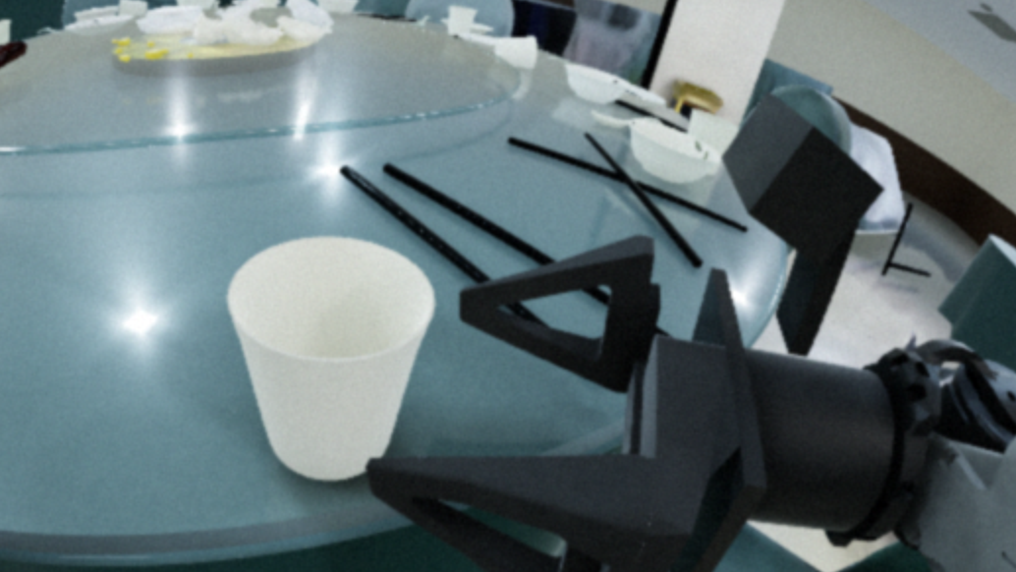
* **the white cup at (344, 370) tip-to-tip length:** 84 millimetres
